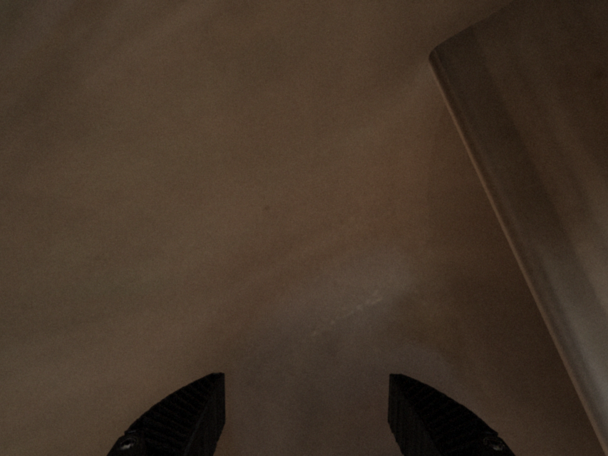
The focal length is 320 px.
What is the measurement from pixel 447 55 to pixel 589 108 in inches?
1.81

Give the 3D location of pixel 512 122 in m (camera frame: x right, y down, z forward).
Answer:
(0.068, -0.035, 0.107)

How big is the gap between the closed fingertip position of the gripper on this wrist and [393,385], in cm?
4.4

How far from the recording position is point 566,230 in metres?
0.10

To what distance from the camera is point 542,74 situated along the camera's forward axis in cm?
10.3

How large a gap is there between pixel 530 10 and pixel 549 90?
0.03m

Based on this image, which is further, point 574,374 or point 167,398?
point 167,398

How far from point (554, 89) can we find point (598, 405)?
10.0 cm

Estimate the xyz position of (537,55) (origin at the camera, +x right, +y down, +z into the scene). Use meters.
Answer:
(0.074, -0.055, 0.103)

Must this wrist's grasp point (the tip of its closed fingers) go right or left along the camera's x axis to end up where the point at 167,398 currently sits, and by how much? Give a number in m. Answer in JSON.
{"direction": "left", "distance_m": 0.059}

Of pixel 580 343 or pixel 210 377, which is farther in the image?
pixel 210 377

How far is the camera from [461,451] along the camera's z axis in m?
0.11

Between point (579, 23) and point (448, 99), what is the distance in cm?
3.9

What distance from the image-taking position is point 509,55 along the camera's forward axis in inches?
4.19

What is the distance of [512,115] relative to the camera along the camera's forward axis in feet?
0.35

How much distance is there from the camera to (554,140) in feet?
0.34

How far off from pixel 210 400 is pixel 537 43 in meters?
0.17

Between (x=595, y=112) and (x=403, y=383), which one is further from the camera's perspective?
(x=403, y=383)

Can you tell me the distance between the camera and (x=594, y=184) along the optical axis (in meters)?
0.10

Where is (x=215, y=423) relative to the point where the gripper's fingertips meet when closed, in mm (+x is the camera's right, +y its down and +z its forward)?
(-40, 4, -26)

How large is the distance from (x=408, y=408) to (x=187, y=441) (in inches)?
3.39

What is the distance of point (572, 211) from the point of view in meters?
0.10

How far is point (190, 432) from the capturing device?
0.11 metres

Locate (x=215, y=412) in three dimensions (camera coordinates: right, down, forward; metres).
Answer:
(-0.039, 0.081, 0.139)
